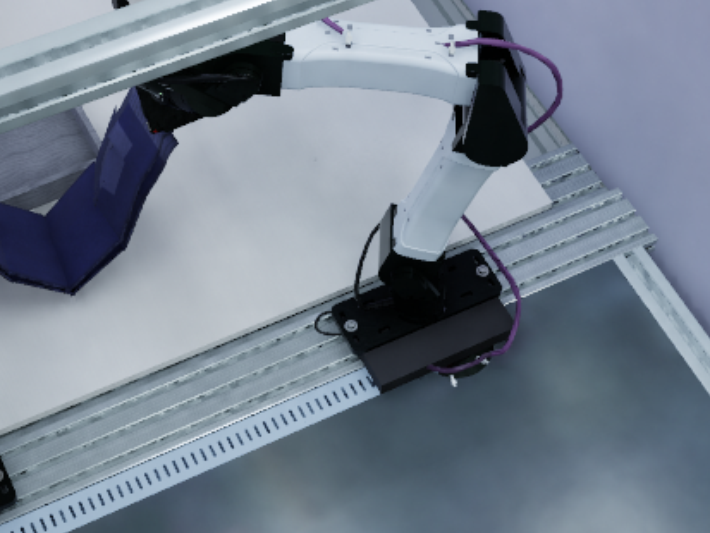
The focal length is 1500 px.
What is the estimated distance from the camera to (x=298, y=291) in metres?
1.797

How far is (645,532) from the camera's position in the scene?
1644 mm

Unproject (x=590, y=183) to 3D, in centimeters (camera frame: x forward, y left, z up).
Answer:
(191.5, -30.2, 10.7)

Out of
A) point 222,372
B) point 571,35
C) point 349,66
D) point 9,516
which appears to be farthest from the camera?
point 571,35

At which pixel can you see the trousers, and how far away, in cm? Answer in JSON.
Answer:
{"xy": [19, 239], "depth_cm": 173.7}

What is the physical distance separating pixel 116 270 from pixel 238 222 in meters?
0.161

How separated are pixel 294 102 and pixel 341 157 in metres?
0.107

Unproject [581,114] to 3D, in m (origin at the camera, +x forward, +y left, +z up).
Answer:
(1.912, -0.290, 0.194)

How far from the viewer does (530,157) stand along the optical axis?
1.958 m

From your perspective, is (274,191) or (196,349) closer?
(196,349)

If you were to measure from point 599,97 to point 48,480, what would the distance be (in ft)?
2.635

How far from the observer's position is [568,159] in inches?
76.19

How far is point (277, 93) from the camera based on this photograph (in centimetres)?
140.5

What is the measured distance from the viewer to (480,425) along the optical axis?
1710mm

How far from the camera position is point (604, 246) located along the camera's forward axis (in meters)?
1.851

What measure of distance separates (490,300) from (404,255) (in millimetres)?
191

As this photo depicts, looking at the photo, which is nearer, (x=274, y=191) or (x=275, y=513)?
(x=275, y=513)

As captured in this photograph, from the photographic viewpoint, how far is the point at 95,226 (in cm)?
174.4
